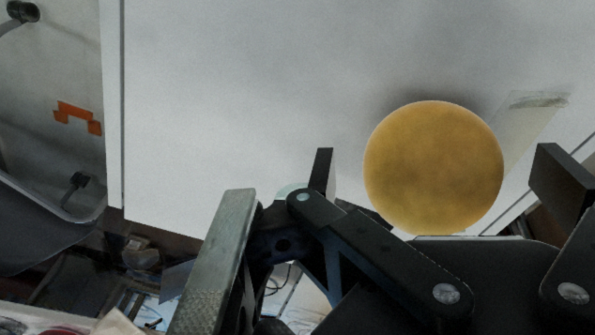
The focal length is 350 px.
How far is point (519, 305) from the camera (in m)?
0.078
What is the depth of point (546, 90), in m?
0.174
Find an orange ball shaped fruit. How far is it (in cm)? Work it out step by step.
Location: (437, 147)
Opposite edges: (362, 168), (503, 168)
Size in the image = 503 − 362 = 141 px
Real size ≈ 6.0 cm
Depth = focal length × real size / size in the image = 350 × 6.0 / 141 = 14.9 cm
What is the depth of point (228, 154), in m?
0.212
